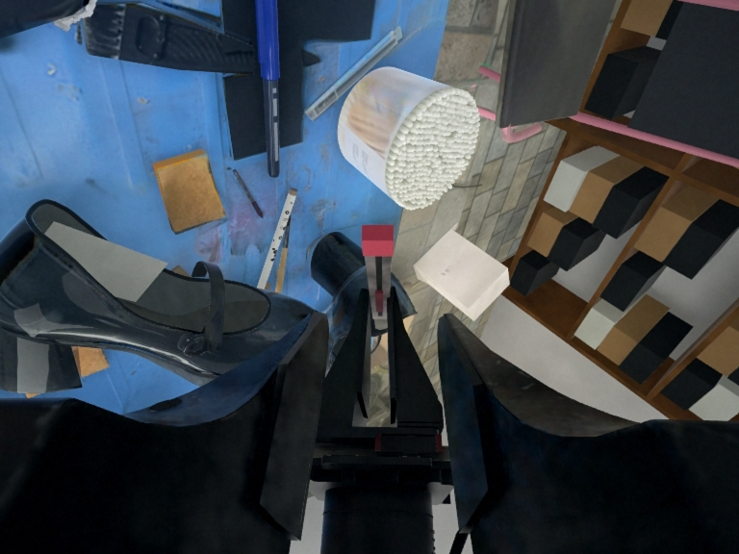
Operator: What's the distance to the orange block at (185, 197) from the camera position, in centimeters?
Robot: That's 29.3cm.
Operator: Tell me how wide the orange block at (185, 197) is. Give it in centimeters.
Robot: The orange block at (185, 197): about 3.7cm.
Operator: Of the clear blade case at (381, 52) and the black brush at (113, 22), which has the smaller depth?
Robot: The black brush is nearer the lens.
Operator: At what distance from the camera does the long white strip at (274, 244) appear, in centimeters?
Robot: That's 37.8cm.
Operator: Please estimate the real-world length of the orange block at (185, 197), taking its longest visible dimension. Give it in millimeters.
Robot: I make the orange block at (185, 197) about 54mm.
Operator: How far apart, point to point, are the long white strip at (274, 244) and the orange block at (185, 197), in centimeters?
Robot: ~9.9cm
